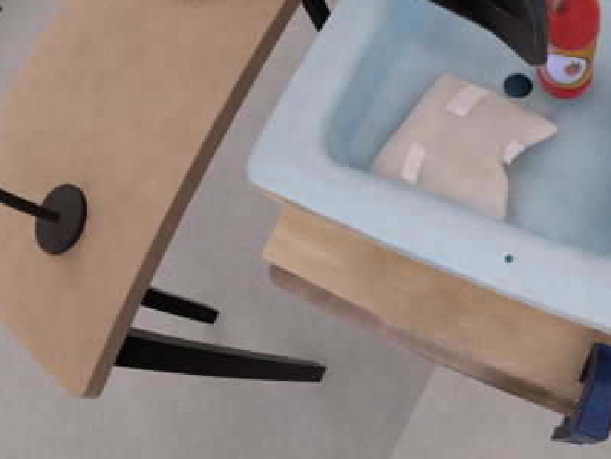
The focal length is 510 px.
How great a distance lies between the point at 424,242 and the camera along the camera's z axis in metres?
0.212

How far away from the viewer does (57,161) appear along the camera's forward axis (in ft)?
1.620

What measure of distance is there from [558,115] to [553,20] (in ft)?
0.229

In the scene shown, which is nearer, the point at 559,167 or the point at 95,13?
the point at 559,167

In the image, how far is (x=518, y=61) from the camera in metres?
0.278

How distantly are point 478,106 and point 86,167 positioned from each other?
1.245 ft

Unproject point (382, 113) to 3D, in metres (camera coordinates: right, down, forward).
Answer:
(0.046, -0.070, 0.300)

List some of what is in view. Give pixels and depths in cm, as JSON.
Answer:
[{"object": "red bottle", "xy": [581, 6], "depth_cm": 19.0}, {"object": "blue clamp", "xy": [605, 403], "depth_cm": 19.6}]

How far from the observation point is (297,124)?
254 mm

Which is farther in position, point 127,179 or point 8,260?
point 8,260

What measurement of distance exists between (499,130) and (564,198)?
0.051 meters

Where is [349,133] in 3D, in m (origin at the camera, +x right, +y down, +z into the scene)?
(0.025, -0.055, 0.287)

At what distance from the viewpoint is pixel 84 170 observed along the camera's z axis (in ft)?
1.546

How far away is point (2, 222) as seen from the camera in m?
0.504

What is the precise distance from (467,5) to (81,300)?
1.274ft

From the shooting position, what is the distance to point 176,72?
46.3 centimetres

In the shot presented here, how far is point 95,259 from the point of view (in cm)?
43.0

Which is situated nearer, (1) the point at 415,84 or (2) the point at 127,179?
(1) the point at 415,84
